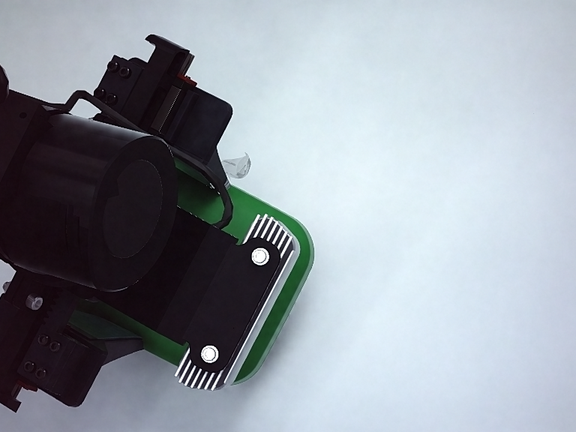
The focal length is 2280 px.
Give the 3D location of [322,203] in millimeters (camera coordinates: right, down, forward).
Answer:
(17, -6, 1142)

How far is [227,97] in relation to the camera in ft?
3.803

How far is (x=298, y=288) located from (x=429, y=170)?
0.128m

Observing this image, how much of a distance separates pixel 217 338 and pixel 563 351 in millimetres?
249

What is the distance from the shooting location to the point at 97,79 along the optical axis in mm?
1161

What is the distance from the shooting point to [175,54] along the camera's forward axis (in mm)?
979

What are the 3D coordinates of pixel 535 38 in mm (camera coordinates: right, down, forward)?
(127, -91, 1171)

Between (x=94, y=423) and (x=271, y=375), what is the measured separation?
8.9 cm

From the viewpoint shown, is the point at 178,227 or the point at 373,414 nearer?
the point at 178,227

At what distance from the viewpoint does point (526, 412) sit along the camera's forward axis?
3.643ft

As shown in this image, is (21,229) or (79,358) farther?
(79,358)

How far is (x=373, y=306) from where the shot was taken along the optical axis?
44.33 inches

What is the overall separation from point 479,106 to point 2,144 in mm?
374

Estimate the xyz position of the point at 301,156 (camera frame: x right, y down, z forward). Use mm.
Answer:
(7, -30, 1150)

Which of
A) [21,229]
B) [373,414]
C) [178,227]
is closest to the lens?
[21,229]

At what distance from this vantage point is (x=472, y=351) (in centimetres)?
112.0

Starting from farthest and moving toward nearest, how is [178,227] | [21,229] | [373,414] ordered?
[373,414], [178,227], [21,229]

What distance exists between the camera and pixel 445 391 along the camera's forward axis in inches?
43.83

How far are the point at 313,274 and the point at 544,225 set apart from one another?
119mm

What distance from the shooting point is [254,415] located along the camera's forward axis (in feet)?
3.636

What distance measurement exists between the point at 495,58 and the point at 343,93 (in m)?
0.081

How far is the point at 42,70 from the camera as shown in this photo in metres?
1.162
